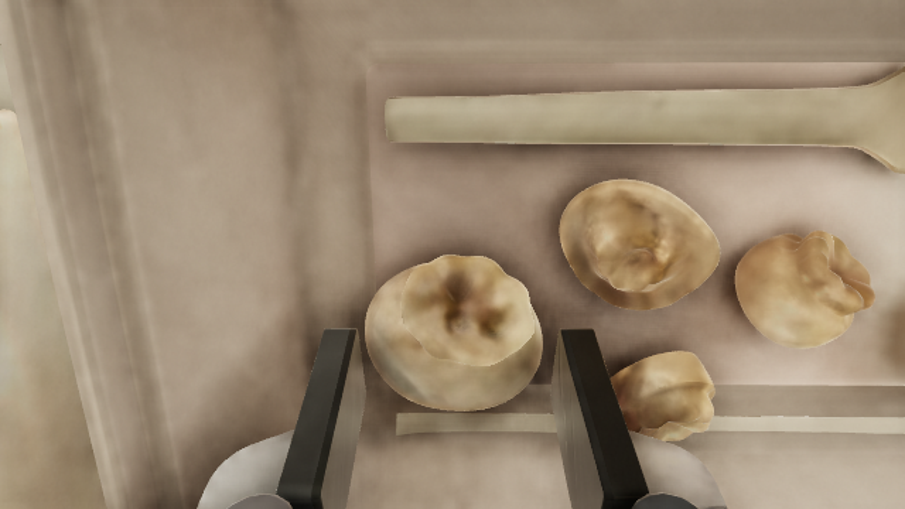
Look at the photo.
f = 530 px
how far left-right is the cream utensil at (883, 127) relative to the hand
Right 85 mm

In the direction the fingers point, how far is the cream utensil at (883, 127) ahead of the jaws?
Approx. 19 mm

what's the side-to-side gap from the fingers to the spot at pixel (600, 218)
Right 28 mm

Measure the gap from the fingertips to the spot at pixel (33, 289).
Approx. 93 mm

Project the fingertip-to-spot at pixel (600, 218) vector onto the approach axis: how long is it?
Approx. 8 mm

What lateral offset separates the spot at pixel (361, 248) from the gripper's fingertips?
Left 22 mm

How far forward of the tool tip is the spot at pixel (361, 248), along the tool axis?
Approx. 18 mm

